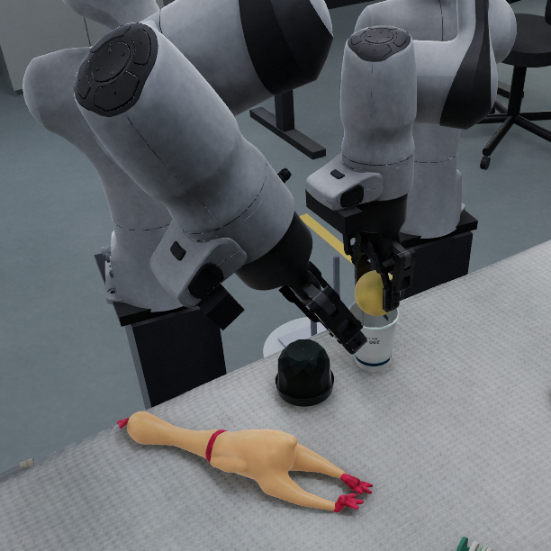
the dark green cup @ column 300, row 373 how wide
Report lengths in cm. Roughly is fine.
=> 7 cm
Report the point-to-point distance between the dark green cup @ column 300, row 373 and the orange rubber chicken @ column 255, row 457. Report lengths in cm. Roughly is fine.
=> 15 cm
